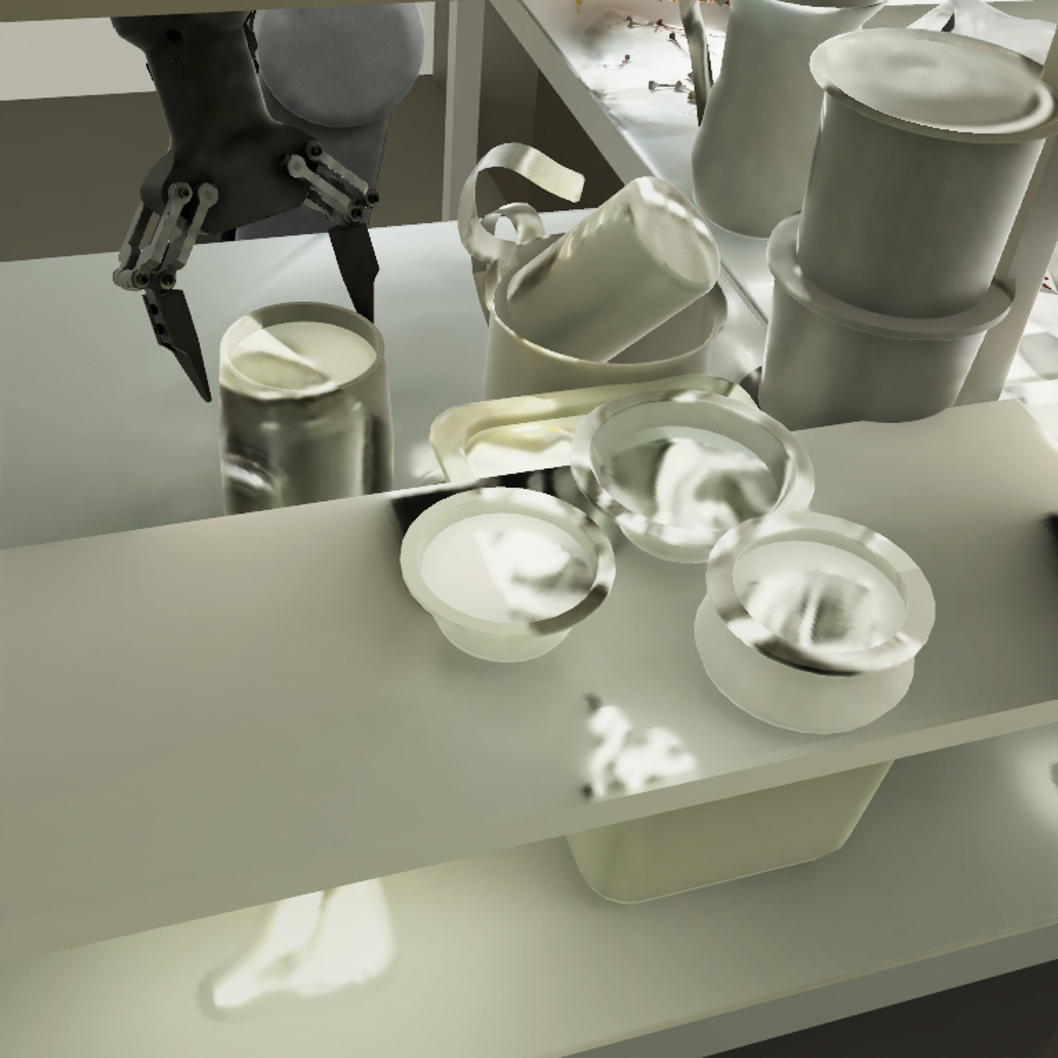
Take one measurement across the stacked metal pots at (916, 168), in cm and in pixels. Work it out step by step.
Physical span ≈ 19.2 cm
Edges: (859, 421), (948, 31)
Span in the image = √((948 - 859)² + (421 - 31)²) = 400 px
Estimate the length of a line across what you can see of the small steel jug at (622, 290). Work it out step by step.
Physical span ≈ 7.1 cm
Edges: (573, 228), (653, 329)
Span in the image = √((653 - 573)² + (329 - 228)²) = 129 px
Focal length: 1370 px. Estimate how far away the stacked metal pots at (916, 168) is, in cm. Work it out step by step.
Depth = focal length · physical span / span in the image = 1370 · 19.2 / 400 = 65.8 cm
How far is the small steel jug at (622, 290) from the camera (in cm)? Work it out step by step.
Depth = focal length · physical span / span in the image = 1370 · 7.1 / 129 = 75.4 cm
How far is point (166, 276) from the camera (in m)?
0.658
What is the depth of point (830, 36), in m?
0.977
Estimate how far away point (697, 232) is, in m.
0.754
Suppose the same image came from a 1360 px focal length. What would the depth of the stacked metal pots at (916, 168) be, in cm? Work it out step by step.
Depth = focal length · physical span / span in the image = 1360 · 19.2 / 400 = 65.3 cm
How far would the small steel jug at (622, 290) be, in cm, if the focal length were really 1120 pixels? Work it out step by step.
Depth = focal length · physical span / span in the image = 1120 · 7.1 / 129 = 61.6 cm
